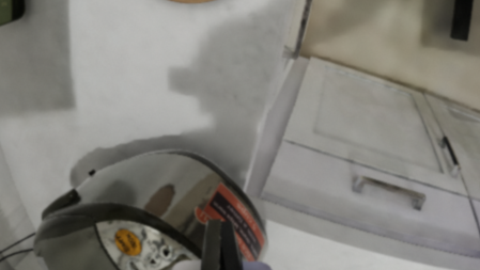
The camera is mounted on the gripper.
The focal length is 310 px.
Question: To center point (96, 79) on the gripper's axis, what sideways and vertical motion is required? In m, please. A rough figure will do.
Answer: 0.17 metres to the left; 0.02 metres up

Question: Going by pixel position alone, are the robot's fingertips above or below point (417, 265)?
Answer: above

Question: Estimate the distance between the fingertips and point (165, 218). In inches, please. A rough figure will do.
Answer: 5 inches

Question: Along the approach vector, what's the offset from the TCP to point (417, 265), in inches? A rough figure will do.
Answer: 5 inches

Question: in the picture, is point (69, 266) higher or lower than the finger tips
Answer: lower

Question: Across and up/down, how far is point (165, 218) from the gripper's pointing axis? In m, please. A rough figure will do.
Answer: 0.05 metres to the left; 0.07 metres down

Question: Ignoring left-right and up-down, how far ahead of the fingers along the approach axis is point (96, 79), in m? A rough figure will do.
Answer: 0.28 metres

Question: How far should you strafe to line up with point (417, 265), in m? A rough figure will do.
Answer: 0.30 metres to the right

